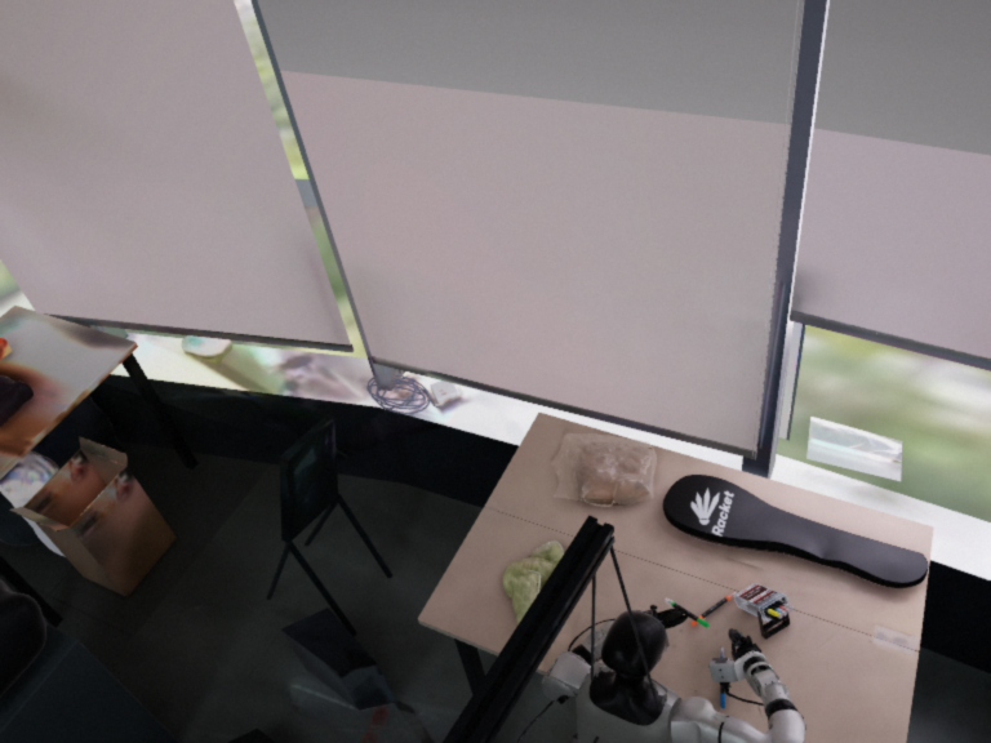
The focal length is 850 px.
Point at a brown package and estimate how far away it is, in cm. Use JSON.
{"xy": [632, 471], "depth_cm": 248.0}
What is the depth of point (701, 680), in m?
2.082
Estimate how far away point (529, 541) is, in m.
2.422
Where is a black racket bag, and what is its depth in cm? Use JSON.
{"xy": [777, 532], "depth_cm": 230.0}
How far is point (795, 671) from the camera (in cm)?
206.9
